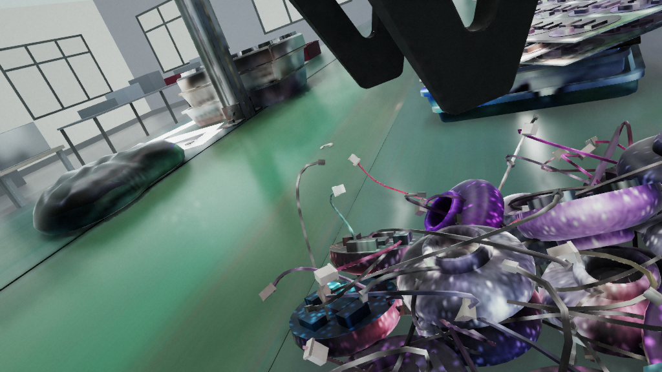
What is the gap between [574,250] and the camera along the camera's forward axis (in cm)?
9.7

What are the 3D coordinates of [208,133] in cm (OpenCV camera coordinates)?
(-21.7, -9.3, 69.5)

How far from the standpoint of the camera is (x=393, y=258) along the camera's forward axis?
0.152 m

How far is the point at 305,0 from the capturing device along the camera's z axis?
0.378ft

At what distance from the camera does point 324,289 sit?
0.149m

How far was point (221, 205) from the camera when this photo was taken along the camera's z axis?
0.341 meters

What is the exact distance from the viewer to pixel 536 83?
0.286 meters

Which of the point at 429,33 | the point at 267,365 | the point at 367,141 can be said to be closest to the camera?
the point at 429,33

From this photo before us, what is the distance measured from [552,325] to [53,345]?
0.252 meters

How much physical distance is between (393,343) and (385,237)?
2.40 inches

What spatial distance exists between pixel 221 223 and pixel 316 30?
0.214m

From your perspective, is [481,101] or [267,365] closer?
[481,101]

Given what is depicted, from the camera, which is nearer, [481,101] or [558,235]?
[481,101]

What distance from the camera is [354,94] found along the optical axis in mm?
582

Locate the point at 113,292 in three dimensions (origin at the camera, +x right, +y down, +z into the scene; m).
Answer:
(-0.143, 0.070, 0.258)

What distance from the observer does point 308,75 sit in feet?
3.320

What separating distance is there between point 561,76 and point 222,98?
563 millimetres
